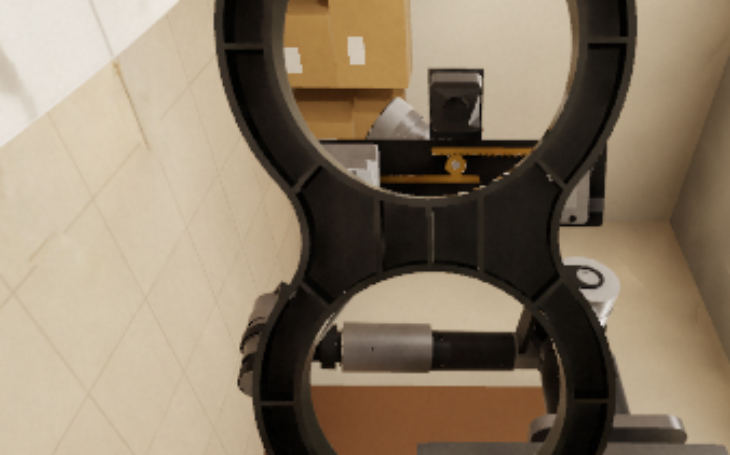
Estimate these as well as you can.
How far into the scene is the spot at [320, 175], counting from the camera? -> 0.092 m
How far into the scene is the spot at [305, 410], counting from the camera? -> 0.094 m
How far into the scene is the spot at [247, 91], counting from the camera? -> 0.093 m
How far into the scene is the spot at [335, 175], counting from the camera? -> 0.087 m
